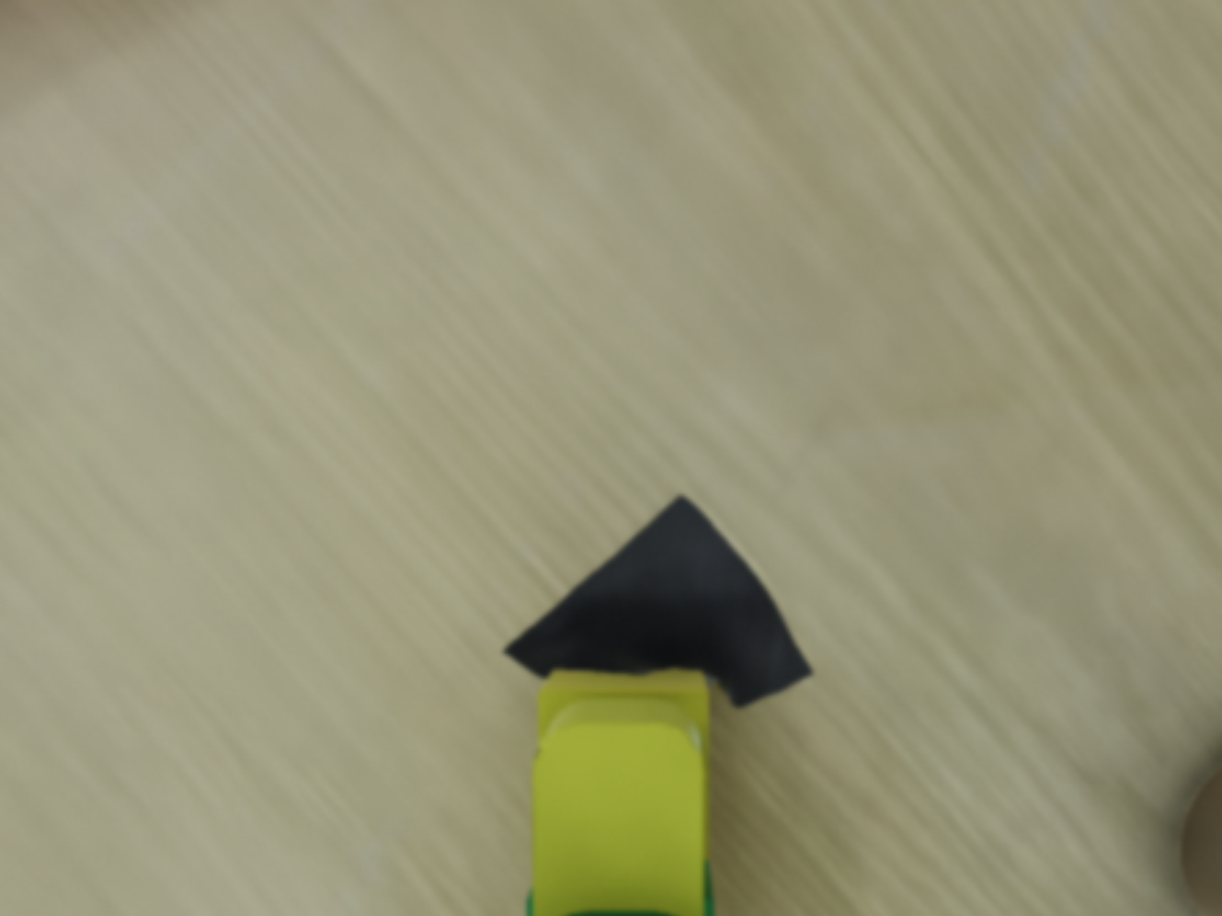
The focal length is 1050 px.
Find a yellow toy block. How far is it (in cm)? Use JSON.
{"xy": [619, 795], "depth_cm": 17.0}
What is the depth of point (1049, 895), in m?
0.234
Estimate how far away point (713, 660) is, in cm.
21.6
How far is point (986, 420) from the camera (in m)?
0.225
